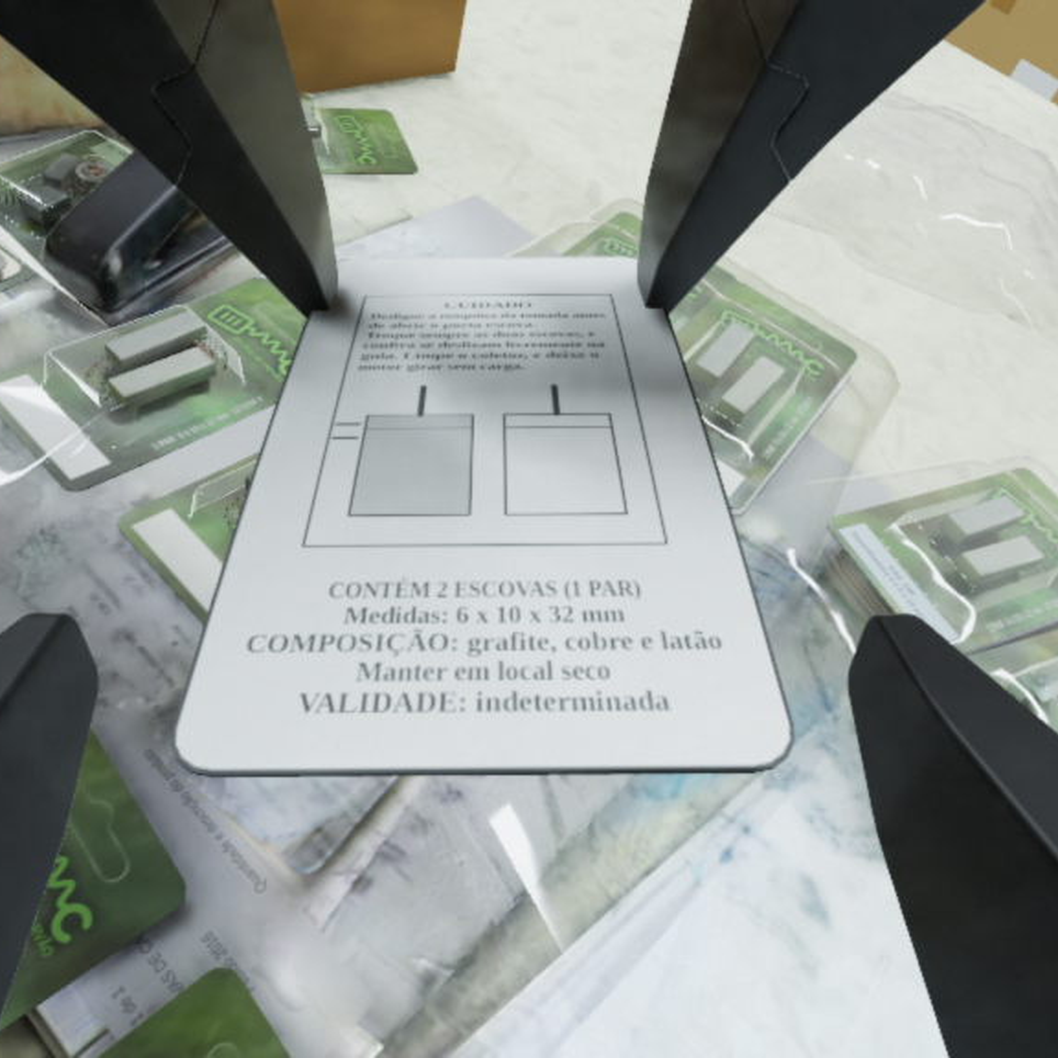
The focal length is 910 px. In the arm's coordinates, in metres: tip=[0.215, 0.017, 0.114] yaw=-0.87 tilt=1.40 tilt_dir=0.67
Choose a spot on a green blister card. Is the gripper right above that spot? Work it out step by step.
Green blister card: pixel (230, 337)
Going straight down, the gripper lands at: (355, 982)
Offset right in the picture ≈ -0.063 m
Offset up in the picture ≈ 0.197 m
Picture right, in the arm's axes = (cos(yaw), sin(yaw)) = (cos(-0.87), sin(-0.87)) = (0.645, -0.764)
Picture up, in the arm's axes = (-sin(yaw), cos(yaw)) = (0.764, 0.645)
Move = offset right × picture right + offset up × picture up = -0.063 × (0.645, -0.764) + 0.197 × (0.764, 0.645) = (0.110, 0.175) m
New position = tip + move = (0.215, 0.017) + (0.110, 0.175) = (0.325, 0.192) m
Length of the move = √(0.110² + 0.175²) = 0.207 m
Lined up (within 0.02 m)? 0.207 ≥ 0.02, so no
